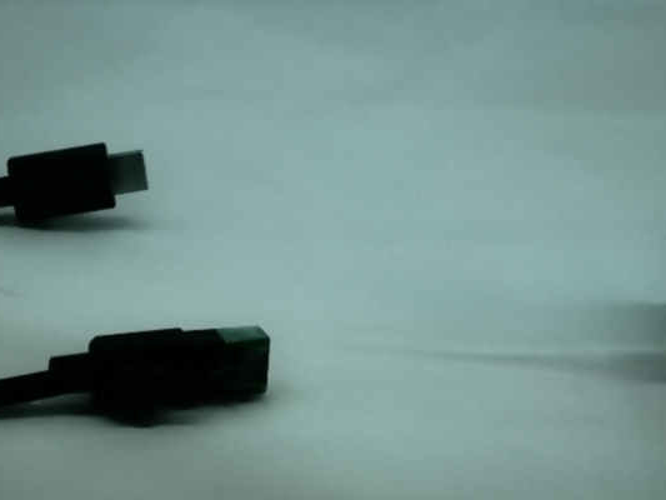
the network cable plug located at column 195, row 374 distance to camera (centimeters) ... 41.4
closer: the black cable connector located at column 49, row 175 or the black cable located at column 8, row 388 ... black cable
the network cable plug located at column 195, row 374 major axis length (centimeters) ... 4.1
